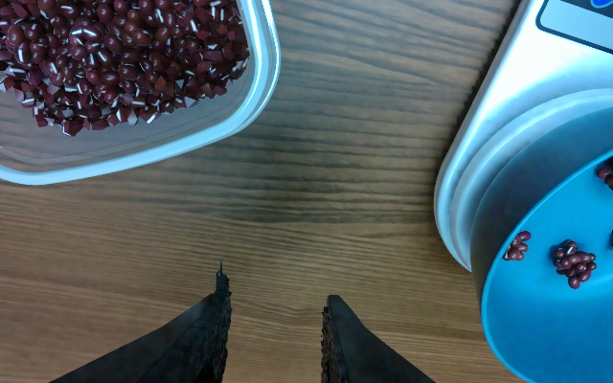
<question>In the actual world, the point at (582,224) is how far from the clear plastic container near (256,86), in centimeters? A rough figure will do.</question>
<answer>Approx. 21 centimeters</answer>
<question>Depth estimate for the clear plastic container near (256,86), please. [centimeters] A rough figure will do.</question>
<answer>Approx. 17 centimeters</answer>
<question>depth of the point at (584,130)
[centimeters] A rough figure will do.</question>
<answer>Approx. 17 centimeters</answer>
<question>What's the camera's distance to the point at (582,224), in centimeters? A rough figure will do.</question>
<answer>Approx. 24 centimeters</answer>
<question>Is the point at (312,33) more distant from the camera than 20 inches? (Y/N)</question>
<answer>N</answer>
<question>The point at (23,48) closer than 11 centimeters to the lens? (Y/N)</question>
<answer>N</answer>
